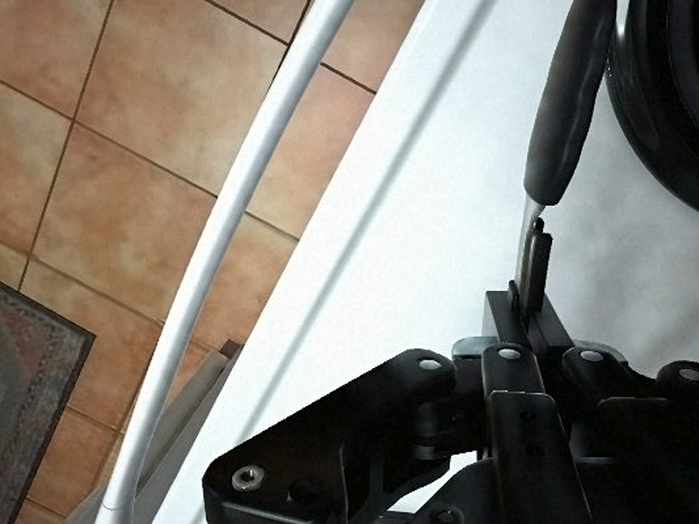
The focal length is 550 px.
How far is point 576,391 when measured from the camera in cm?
11.2

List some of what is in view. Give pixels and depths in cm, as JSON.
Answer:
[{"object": "utensil", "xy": [547, 176], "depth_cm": 12.5}, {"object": "oven door", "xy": [230, 215], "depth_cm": 32.4}]

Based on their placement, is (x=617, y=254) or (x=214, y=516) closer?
(x=214, y=516)

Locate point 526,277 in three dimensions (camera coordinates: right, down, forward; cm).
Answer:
(4.7, 0.4, 14.4)

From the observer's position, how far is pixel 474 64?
0.224m

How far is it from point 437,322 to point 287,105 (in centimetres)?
14.5

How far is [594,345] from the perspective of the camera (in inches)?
5.31

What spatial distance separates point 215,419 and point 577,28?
24.6 centimetres

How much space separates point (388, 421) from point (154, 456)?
2.990ft

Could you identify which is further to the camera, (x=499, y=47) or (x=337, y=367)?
(x=337, y=367)

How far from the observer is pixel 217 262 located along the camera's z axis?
343 mm

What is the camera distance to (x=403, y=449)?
0.125 metres

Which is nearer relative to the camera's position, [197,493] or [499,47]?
[499,47]

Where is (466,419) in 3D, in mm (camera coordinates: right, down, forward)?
(25, 34, 118)

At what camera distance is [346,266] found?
25.8 centimetres

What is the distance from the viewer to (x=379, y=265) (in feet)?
0.838

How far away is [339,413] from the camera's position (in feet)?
0.330

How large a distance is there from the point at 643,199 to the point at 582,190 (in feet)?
0.084
